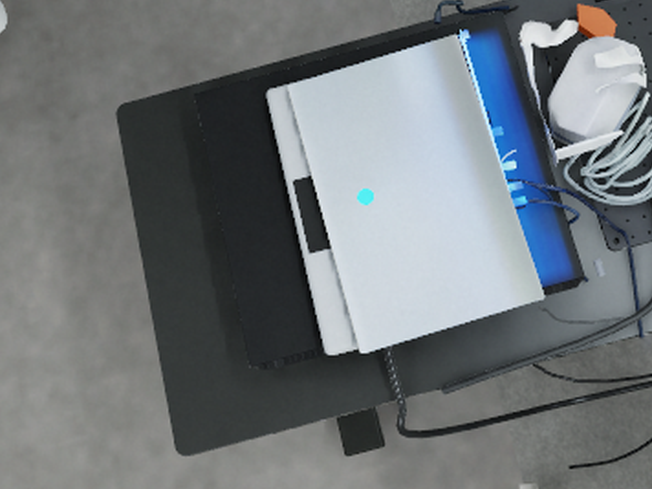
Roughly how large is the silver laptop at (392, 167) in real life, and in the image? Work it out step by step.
Actual span: about 39.7 cm
Endpoints: (361, 62), (442, 329)
Span in the image = sqrt((442 - 361)^2 + (329 - 62)^2) = 279 px
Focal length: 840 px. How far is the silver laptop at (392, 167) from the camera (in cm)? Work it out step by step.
Distance from the camera = focal length * actual span / span in the image = 840 * 39.7 / 279 = 119.5 cm
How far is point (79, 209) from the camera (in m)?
2.113
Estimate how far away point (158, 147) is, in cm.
134.1
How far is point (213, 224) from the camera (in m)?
1.304
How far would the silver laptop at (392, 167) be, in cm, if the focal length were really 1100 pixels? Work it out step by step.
Distance from the camera = focal length * actual span / span in the image = 1100 * 39.7 / 279 = 156.5 cm
